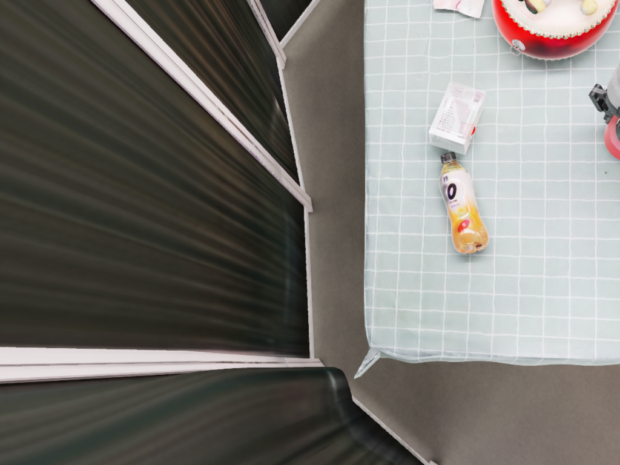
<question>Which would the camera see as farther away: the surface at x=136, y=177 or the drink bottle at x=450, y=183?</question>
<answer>I'd go with the drink bottle at x=450, y=183.</answer>
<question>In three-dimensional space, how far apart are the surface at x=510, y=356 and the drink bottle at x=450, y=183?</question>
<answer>Around 0.36m, point to point.</answer>
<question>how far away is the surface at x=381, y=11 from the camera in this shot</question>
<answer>1.59m.</answer>
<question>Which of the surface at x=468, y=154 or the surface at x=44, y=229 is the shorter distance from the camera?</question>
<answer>That's the surface at x=44, y=229.</answer>
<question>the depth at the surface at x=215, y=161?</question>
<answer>Depth: 1.37m.</answer>
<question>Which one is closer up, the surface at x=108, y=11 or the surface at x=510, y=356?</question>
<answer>The surface at x=108, y=11 is nearer the lens.</answer>
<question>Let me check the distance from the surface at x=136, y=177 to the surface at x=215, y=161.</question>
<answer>Best guess: 0.35m.</answer>
